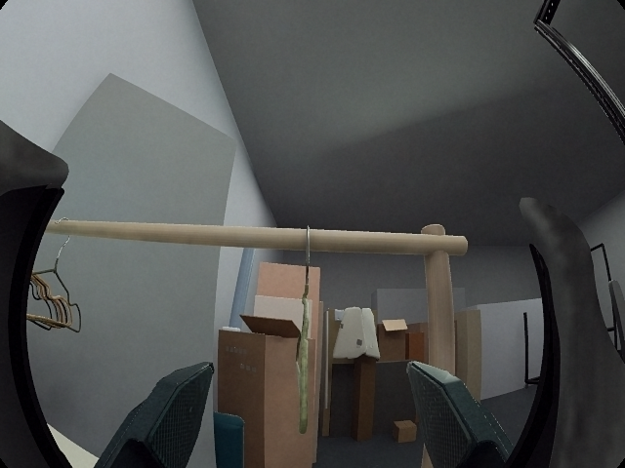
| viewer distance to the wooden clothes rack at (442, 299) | 0.264 m. |
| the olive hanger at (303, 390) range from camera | 0.118 m. |
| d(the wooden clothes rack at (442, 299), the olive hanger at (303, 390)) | 0.209 m. |
